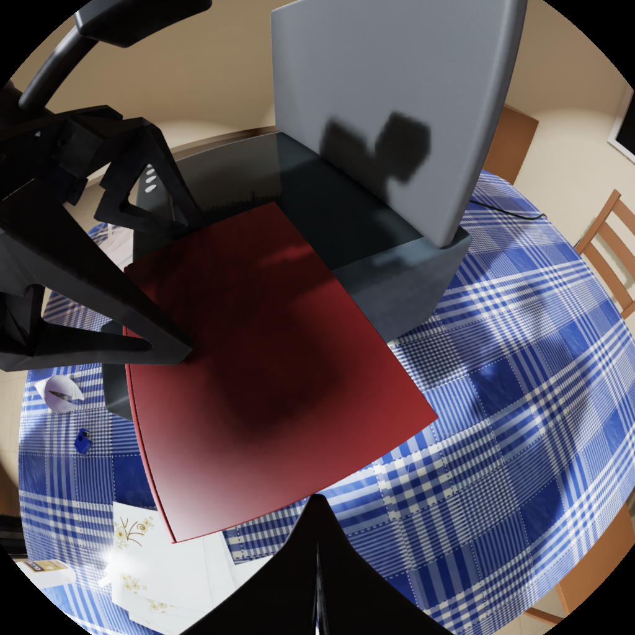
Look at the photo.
### Need the left-right offset of the surface at (547,501) wrt the fingertips. [metres] Number only. Use signs: + is right.
0.289

### What is the projected distance from the fingertips to the red notebook along the approach direction in metres? Number only.
0.028

### Estimate the straight-line distance from the gripper tips to the surface at (356,395). [metres] Number only.
0.042

### What 3D move, in the hand's own frame, puts the fingertips on the surface at (187,329) in metres? Number only. Use signs: + is right and up and forward.
[-0.056, 0.054, 0.038]

### What left/right and up/down correction puts the red notebook dead ahead of the jaws in metres? Number only. Count right and up as positive.
[-0.015, 0.045]

### need the TCP aimed at the surface at (547,501), camera frame up or down?
down

